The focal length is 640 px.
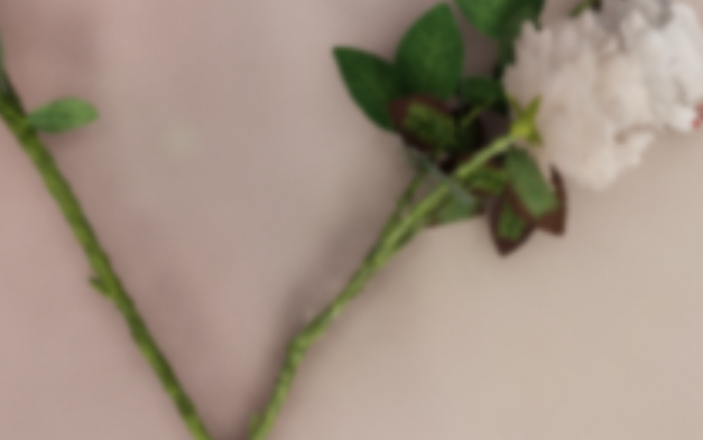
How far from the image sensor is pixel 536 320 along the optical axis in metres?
0.267

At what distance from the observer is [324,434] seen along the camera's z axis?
0.261 meters

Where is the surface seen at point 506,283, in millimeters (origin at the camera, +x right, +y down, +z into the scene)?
(69, 28, 270)

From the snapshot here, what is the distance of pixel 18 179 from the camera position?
0.921 ft

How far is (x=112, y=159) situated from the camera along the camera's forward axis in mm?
282

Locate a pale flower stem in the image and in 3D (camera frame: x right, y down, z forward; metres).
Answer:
(650, 55), at (0.117, -0.064, 0.234)

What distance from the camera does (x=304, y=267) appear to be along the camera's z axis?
0.273m

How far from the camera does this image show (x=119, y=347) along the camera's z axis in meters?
0.269

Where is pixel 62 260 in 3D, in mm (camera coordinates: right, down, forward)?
(-102, 17, 275)

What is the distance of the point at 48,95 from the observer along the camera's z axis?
0.287m

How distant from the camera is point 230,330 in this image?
269mm
